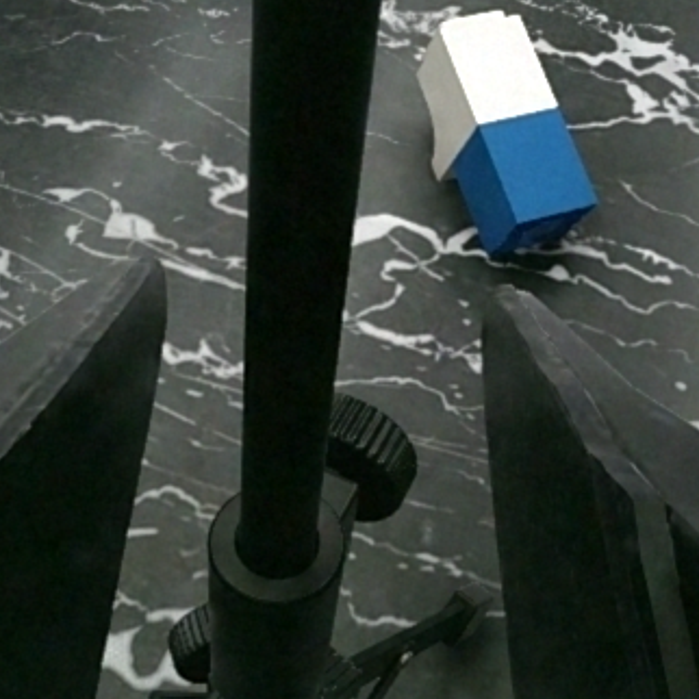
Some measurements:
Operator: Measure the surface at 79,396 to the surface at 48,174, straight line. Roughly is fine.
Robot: 34 cm
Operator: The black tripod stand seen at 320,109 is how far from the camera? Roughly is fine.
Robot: 9 cm
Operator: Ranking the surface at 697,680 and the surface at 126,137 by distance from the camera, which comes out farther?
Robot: the surface at 126,137
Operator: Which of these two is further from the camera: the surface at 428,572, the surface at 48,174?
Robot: the surface at 48,174
